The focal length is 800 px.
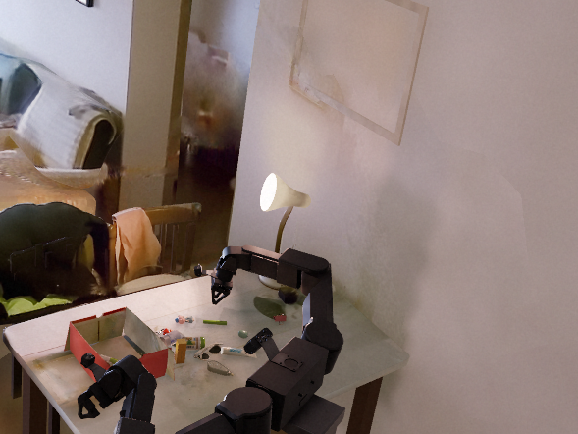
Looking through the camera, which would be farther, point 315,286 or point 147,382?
point 315,286

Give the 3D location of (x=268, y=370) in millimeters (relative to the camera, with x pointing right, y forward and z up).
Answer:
(-54, 2112, -403)

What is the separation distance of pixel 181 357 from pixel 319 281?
51.3 centimetres

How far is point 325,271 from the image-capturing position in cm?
261.0

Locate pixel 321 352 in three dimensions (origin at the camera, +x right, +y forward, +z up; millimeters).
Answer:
(89, 2221, -375)

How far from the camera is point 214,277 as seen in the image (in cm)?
275.1

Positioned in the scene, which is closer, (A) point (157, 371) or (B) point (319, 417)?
(B) point (319, 417)

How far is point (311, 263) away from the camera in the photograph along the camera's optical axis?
8.617 ft

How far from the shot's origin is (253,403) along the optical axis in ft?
6.508

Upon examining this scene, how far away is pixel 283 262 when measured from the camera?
2640mm

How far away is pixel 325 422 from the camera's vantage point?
7.005 feet

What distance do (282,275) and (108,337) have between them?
2.012 ft

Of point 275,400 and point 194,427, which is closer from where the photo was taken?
point 194,427

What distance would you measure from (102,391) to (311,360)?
55.3cm

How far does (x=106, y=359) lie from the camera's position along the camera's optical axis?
256.4cm

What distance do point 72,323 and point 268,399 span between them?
0.863 m

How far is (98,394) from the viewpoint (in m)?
1.992
